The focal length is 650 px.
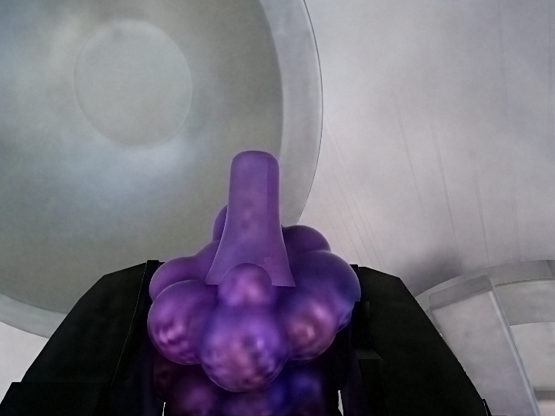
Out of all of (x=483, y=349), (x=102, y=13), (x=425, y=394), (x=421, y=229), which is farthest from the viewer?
(x=102, y=13)

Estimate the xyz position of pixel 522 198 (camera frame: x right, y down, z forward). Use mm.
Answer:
(66, -2, 175)

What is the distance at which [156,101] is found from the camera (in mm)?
249

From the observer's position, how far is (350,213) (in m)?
0.187

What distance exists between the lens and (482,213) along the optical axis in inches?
7.04

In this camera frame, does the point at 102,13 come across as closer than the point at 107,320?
No

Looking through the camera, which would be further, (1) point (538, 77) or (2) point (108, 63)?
(2) point (108, 63)

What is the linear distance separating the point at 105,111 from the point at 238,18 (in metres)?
0.072

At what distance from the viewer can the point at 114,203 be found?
254 millimetres

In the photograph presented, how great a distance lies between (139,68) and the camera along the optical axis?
0.246 m

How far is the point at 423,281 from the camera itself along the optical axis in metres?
0.188

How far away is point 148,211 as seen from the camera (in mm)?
250

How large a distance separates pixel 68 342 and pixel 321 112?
0.324ft

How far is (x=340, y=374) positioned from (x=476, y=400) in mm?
29

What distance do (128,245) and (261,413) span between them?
152 millimetres

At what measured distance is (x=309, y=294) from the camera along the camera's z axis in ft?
0.350

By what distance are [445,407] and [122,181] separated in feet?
0.622

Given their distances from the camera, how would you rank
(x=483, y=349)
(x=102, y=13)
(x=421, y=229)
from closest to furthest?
1. (x=483, y=349)
2. (x=421, y=229)
3. (x=102, y=13)

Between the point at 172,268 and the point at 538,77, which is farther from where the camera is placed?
the point at 538,77

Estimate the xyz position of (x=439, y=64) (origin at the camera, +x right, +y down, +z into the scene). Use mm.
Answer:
(42, -37, 169)

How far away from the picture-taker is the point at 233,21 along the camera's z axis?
217 mm

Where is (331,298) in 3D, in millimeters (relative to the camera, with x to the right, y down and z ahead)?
(9, 15, 108)
